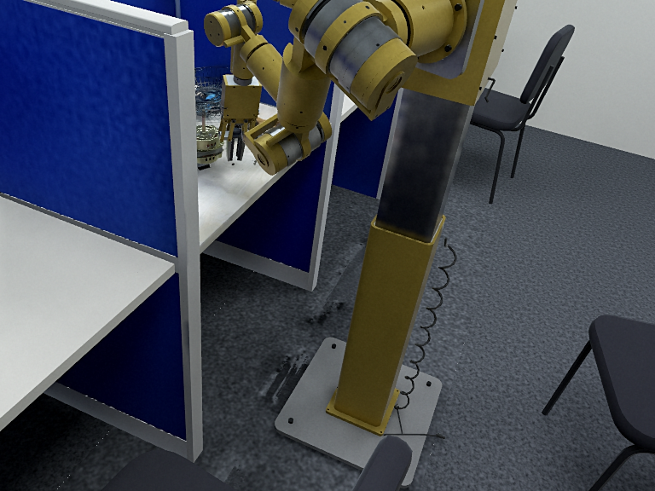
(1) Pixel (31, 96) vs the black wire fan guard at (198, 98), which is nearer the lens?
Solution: pixel (31, 96)
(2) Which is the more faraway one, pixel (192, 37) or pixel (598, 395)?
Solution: pixel (598, 395)
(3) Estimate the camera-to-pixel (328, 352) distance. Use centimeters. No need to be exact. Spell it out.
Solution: one hundred ninety-six centimetres
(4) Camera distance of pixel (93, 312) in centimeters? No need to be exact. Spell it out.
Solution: one hundred one centimetres
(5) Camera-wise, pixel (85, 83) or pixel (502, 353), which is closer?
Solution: pixel (85, 83)
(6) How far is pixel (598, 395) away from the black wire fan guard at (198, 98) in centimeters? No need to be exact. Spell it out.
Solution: one hundred seventy-four centimetres
